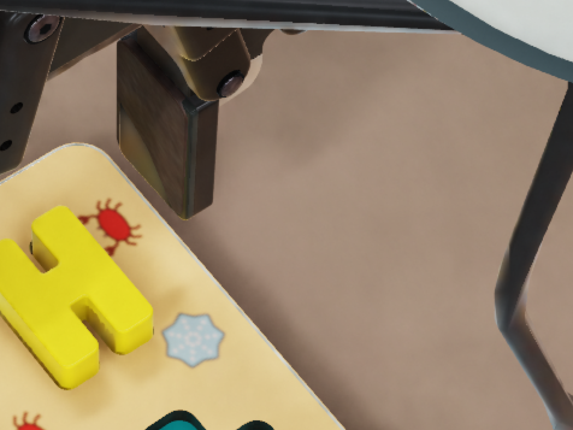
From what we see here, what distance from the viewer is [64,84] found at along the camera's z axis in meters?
0.515

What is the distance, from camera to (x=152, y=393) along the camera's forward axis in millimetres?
468

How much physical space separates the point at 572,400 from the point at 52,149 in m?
0.192

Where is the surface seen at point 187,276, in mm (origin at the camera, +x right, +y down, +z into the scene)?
(-20, 12, 483)

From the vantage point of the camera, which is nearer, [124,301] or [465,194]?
[124,301]

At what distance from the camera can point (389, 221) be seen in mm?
501

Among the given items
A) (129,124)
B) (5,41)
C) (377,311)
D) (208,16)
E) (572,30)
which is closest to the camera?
(572,30)

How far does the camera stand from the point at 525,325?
30.6cm

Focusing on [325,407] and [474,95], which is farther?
[474,95]

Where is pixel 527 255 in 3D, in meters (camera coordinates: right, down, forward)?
(0.029, 0.005, 0.290)

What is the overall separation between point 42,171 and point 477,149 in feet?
0.307

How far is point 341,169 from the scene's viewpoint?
0.507m

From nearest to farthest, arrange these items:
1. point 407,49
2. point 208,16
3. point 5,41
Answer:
point 208,16 → point 5,41 → point 407,49

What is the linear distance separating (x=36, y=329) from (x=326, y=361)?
6.0 centimetres

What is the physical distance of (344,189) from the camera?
0.505m

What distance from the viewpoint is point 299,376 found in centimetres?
47.2

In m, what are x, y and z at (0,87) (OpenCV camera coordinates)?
(-0.044, -0.020, 0.371)

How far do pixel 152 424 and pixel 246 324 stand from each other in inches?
1.15

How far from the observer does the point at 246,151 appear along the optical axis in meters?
0.508

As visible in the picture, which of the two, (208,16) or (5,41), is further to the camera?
(5,41)

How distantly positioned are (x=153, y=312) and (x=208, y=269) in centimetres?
2.0

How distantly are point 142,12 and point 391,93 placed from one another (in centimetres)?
26.7

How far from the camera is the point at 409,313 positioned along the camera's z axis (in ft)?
1.607
